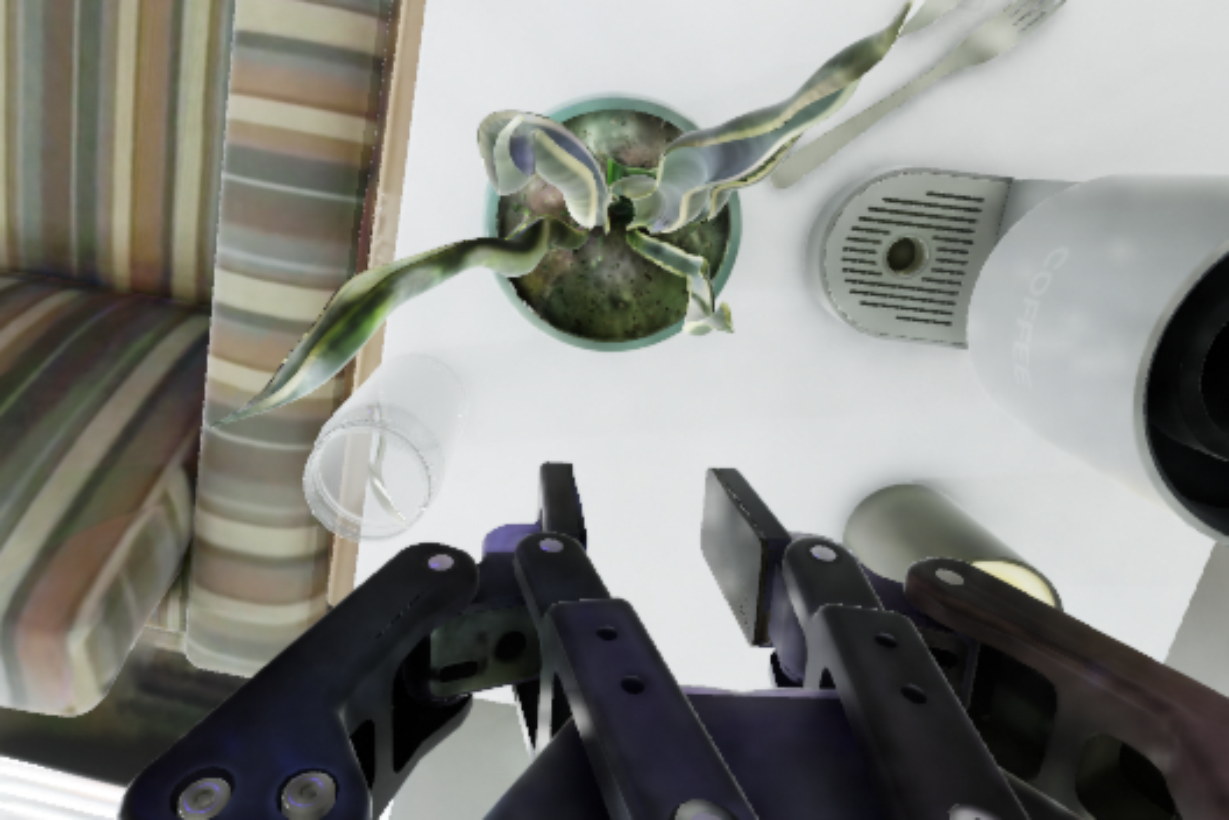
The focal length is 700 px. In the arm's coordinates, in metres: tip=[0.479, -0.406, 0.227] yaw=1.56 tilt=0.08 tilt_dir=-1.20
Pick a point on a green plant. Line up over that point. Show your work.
Green plant: pixel (585, 178)
Going straight down, the gripper lands at: (596, 306)
Gap right in the picture: about -0.015 m
Gap up in the picture: about 0.073 m
Picture right, in the arm's axes = (cos(yaw), sin(yaw)) = (cos(1.56), sin(1.56)) = (0.011, 1.000)
Picture up, in the arm's axes = (-sin(yaw), cos(yaw)) = (-1.000, 0.011)
Move = gap right * picture right + gap up * picture up = -0.015 * (0.011, 1.000) + 0.073 * (-1.000, 0.011) = (-0.073, -0.014) m
New position = tip + move = (0.479, -0.406) + (-0.073, -0.014) = (0.406, -0.420) m
Length of the move = sqrt((-0.073)^2 + (-0.014)^2) = 0.074 m
Lined up already (within 0.02 m)? 0.074 >= 0.02, so no
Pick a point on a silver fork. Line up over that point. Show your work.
Silver fork: pixel (978, 47)
Going straight down, the gripper lands at: (596, 306)
Gap right in the picture: about 0.218 m
Gap up in the picture: about 0.153 m
Picture right, in the arm's axes = (cos(yaw), sin(yaw)) = (cos(1.56), sin(1.56)) = (0.011, 1.000)
Picture up, in the arm's axes = (-sin(yaw), cos(yaw)) = (-1.000, 0.011)
Move = gap right * picture right + gap up * picture up = 0.218 * (0.011, 1.000) + 0.153 * (-1.000, 0.011) = (-0.151, 0.220) m
New position = tip + move = (0.479, -0.406) + (-0.151, 0.220) = (0.328, -0.186) m
Length of the move = sqrt((-0.151)^2 + 0.220^2) = 0.267 m
Lined up already (within 0.02 m)? 0.267 >= 0.02, so no
